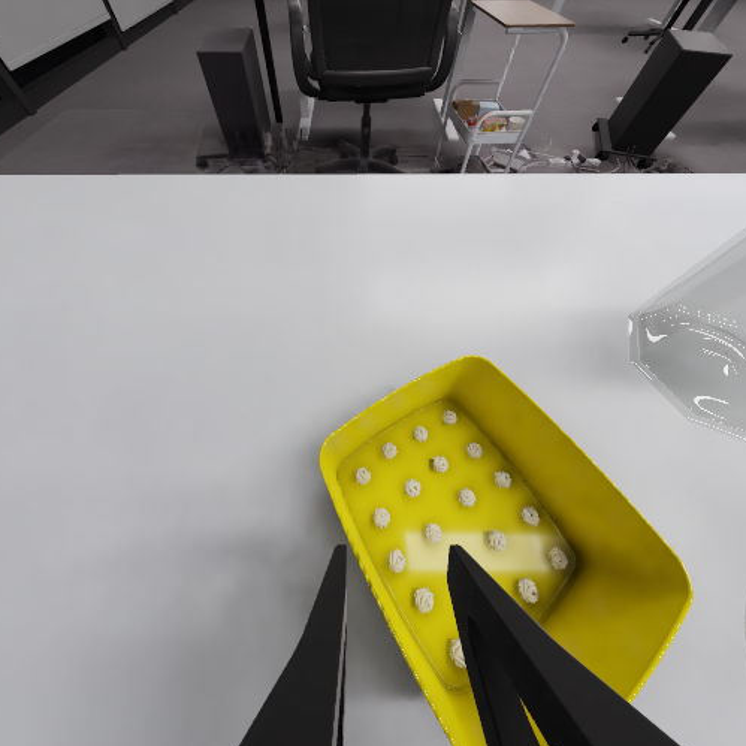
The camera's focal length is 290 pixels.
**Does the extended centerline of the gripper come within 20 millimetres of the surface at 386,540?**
No

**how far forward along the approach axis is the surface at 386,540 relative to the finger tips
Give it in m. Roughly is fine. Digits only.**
0.06

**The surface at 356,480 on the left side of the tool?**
Yes

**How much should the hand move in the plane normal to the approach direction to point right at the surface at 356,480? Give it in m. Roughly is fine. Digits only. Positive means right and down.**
[-0.01, 0.03]

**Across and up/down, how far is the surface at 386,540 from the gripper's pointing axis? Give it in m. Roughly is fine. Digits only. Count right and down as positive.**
[0.01, 0.06]

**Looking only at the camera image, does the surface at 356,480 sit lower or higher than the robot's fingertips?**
Higher

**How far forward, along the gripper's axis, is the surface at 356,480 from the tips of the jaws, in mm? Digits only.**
76

